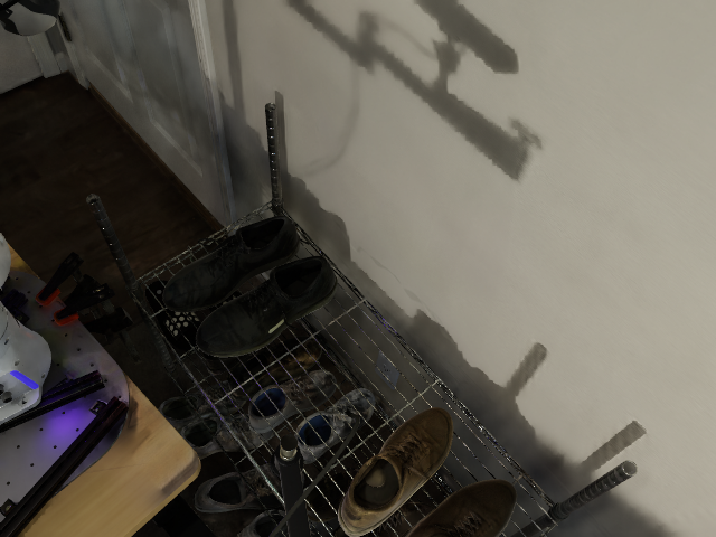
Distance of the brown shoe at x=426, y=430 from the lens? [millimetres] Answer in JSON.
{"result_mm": 1178}
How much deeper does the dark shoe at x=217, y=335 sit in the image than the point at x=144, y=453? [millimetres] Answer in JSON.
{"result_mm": 207}
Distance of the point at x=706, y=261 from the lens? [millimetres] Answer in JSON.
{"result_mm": 712}
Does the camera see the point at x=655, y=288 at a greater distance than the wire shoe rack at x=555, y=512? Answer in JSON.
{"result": false}
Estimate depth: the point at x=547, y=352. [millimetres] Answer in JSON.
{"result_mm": 1052}
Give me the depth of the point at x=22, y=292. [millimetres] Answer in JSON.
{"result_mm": 1176}
